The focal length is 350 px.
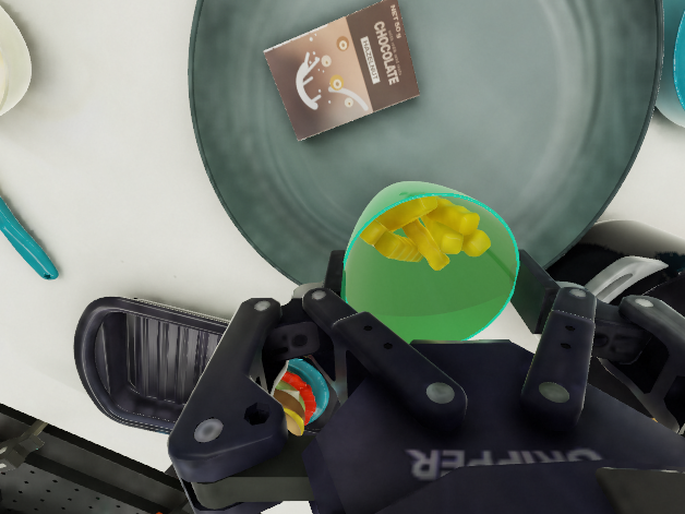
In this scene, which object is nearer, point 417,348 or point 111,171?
point 417,348

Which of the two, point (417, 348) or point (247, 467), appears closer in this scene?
point (247, 467)

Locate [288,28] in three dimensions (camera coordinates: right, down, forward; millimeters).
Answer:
(-29, -128, 206)

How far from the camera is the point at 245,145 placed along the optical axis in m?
0.234

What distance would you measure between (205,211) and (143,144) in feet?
0.186

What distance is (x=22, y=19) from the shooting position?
223 mm

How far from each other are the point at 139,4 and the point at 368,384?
0.815 ft

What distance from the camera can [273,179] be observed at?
24.5 centimetres

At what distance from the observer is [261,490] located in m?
0.075

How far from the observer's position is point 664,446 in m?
0.068

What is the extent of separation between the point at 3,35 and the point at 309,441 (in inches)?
10.09

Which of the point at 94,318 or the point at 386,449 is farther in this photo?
the point at 94,318

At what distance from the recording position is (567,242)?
0.217 m

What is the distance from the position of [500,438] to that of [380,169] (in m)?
0.191

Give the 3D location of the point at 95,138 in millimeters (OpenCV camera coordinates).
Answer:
(-165, -79, 250)

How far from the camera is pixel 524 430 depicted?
72mm

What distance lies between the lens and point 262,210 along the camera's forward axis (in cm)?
24.7

